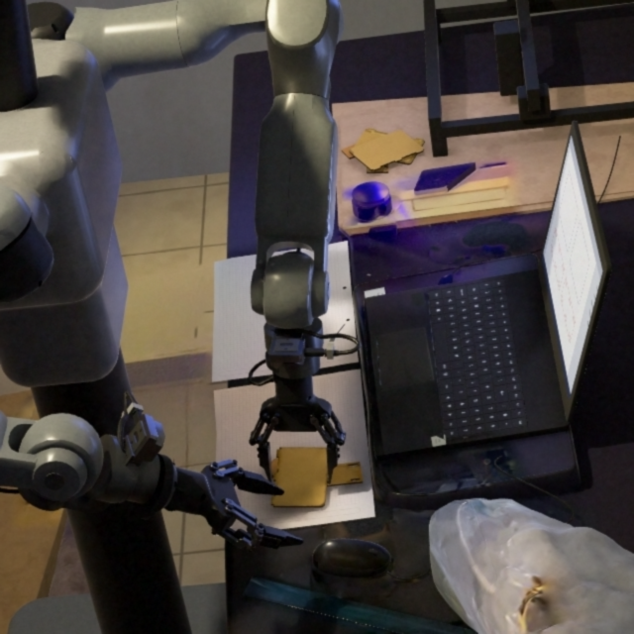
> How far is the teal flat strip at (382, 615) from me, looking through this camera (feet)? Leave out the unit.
8.3
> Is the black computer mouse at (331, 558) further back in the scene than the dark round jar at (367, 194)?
No
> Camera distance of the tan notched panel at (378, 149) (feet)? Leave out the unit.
10.9
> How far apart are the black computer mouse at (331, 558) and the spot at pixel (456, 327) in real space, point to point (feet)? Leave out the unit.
1.5
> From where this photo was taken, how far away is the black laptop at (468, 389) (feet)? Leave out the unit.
9.1
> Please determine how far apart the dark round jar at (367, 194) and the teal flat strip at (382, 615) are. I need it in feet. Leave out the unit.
2.8
